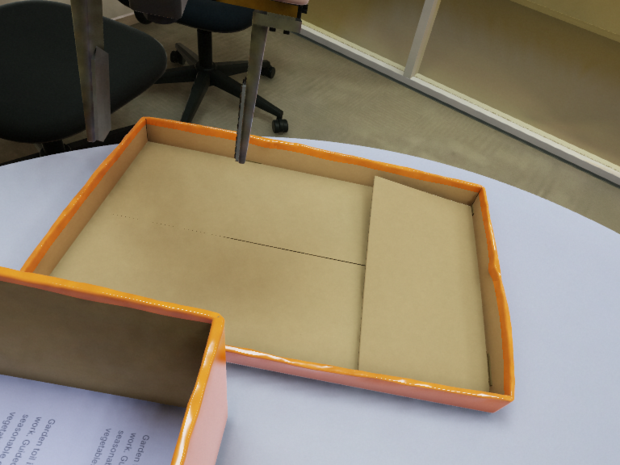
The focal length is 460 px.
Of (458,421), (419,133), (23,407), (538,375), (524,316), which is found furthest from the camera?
(419,133)

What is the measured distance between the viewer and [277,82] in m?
2.071

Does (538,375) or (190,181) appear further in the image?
(190,181)

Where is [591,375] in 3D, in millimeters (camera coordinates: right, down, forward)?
(261, 133, 412)

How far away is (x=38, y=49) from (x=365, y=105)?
4.237ft

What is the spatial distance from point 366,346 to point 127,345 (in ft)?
0.645

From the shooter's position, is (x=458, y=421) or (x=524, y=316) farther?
(x=524, y=316)

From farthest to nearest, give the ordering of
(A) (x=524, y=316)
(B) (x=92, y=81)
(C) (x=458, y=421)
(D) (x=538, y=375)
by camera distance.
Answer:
(A) (x=524, y=316)
(D) (x=538, y=375)
(C) (x=458, y=421)
(B) (x=92, y=81)

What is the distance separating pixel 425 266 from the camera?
1.512 ft

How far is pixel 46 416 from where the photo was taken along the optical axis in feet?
1.065

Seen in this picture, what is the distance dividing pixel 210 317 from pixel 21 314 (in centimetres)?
11.5

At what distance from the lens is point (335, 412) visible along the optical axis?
14.25 inches

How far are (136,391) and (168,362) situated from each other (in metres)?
0.064

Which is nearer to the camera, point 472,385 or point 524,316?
point 472,385

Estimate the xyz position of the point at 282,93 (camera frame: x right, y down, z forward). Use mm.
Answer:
(-118, -608, 2018)

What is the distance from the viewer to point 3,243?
433mm

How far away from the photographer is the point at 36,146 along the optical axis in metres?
1.429

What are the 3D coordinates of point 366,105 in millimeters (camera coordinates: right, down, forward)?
(258, -569, 2047)

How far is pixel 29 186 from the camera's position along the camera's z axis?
1.584 feet

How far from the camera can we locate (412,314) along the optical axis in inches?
16.63

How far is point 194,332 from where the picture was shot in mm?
254

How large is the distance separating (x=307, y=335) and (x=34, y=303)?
0.691 feet

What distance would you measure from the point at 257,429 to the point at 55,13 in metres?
1.297
